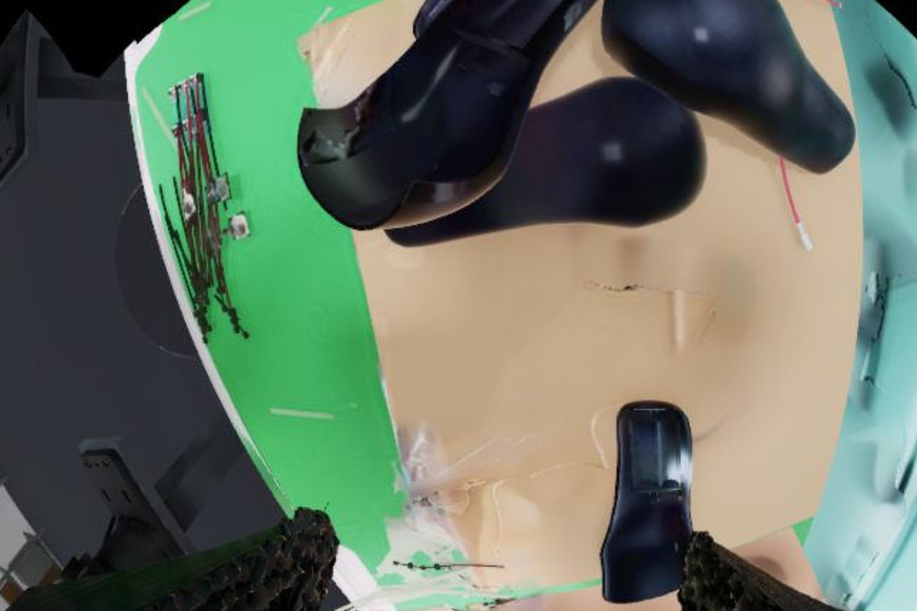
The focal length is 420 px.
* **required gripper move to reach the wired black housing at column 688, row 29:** Right: 2.1 inches, up: 5.5 inches, forward: 2.0 inches.
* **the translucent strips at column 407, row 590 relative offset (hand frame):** Left: 3.5 inches, down: 7.5 inches, forward: 5.3 inches.
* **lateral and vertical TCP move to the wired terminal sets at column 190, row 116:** Left: 6.6 inches, up: 5.8 inches.
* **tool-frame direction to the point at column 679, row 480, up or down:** Down.
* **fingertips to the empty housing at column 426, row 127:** Left: 1.5 inches, up: 4.5 inches, forward: 3.6 inches.
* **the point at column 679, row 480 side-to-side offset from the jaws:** Right: 3.8 inches.
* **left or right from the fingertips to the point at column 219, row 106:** Left.
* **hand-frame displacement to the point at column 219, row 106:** Left: 6.1 inches, up: 5.9 inches, forward: 4.0 inches.
